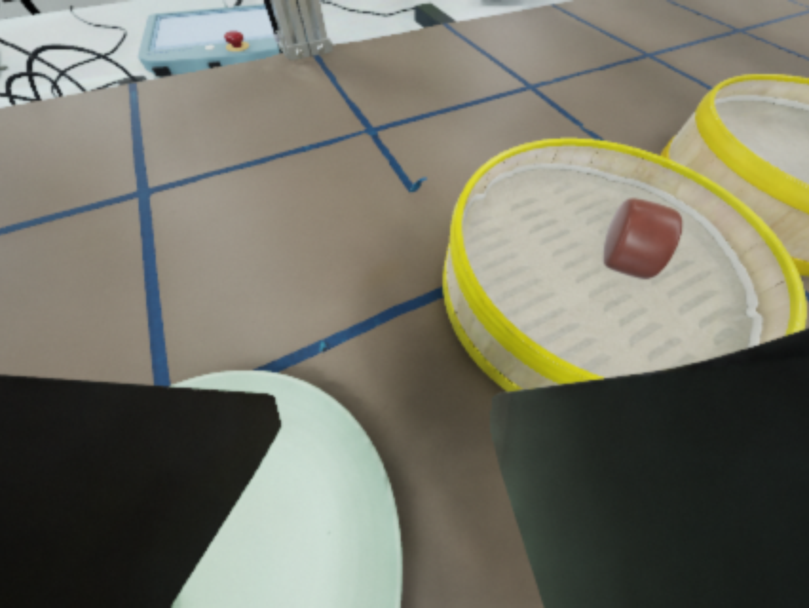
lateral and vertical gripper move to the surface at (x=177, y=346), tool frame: Left by 172 mm, down by 57 mm.
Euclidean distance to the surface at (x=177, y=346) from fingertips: 221 mm.
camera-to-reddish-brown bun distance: 205 mm.
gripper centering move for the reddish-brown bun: Right by 160 mm, up by 28 mm.
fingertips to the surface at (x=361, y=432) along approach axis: 60 mm.
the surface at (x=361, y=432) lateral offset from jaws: Left by 24 mm.
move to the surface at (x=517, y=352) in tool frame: Right by 62 mm, down by 29 mm, forward by 75 mm.
